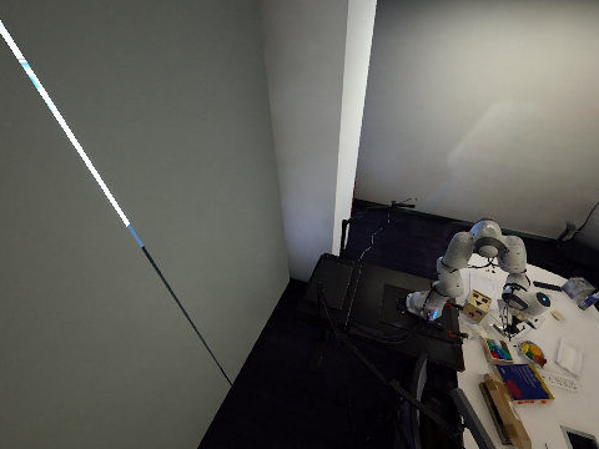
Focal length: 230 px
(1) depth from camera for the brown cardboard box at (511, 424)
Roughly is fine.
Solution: 97 cm
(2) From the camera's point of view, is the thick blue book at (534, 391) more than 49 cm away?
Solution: yes
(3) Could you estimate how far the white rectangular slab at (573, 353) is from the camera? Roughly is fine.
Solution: 123 cm
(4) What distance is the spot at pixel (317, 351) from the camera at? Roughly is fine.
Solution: 207 cm
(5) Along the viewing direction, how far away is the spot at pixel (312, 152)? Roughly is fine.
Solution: 166 cm
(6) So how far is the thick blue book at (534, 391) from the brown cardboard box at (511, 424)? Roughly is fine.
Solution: 32 cm
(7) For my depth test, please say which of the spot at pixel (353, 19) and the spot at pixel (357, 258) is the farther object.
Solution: the spot at pixel (357, 258)
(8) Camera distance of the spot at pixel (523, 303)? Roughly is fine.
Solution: 96 cm
